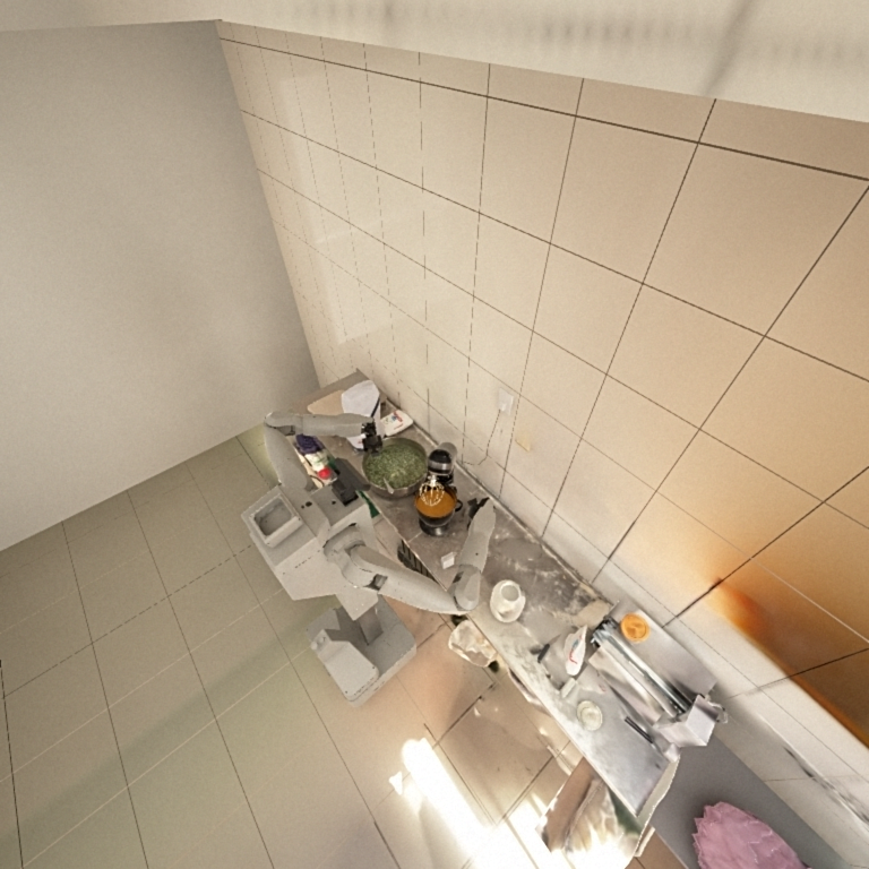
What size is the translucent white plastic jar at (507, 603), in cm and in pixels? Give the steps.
Actual size ≈ 20.2 cm
Edge pixels: (507, 580), (507, 622)
Apparent size = 622 - 580 = 42 px
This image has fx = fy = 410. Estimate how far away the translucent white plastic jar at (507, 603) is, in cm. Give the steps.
Distance = focal length * actual size / apparent size = 410 * 20.2 / 42 = 197.2 cm
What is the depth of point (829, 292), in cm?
84.2
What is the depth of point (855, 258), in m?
0.789
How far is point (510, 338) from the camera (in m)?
1.661
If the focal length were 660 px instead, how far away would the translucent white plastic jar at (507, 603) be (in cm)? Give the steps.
Distance = focal length * actual size / apparent size = 660 * 20.2 / 42 = 317.4 cm
